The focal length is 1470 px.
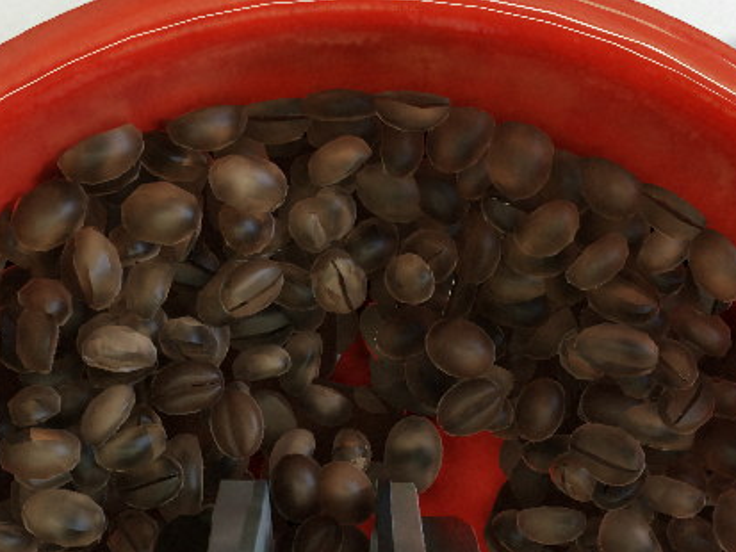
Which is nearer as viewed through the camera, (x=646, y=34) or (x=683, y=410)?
(x=646, y=34)

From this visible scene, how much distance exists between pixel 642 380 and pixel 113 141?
0.252 feet

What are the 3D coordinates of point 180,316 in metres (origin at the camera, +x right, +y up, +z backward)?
(-0.026, -0.006, -0.201)

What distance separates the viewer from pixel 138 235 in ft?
0.604

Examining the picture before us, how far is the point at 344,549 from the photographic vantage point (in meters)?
0.203

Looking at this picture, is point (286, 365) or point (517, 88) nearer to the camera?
point (517, 88)

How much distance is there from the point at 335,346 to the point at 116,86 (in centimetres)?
6.2

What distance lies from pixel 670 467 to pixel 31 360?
0.288ft

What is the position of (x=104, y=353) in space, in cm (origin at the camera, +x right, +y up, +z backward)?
(-3.4, -1.0, -18.6)

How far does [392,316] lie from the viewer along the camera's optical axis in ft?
0.669

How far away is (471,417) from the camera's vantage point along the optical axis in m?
0.199

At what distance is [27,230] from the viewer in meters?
0.181

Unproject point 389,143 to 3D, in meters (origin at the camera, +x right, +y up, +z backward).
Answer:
(0.003, 0.017, -0.191)

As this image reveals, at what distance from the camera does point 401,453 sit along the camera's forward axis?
0.210 meters

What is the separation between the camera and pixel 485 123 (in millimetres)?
189

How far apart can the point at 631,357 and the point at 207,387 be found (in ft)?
0.185

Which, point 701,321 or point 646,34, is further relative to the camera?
point 701,321

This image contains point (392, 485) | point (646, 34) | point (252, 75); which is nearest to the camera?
point (646, 34)

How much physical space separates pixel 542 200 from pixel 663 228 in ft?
0.053

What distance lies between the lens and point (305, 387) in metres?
0.209

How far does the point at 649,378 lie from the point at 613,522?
0.020m

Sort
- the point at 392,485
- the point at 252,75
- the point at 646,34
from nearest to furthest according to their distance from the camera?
the point at 646,34 → the point at 252,75 → the point at 392,485

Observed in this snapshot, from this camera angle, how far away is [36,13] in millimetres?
209
